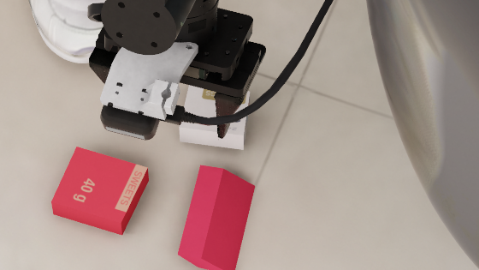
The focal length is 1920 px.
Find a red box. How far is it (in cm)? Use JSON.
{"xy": [89, 193], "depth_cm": 156.5}
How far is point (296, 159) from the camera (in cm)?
160.8
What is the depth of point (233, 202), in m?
1.58
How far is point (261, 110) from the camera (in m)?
1.63
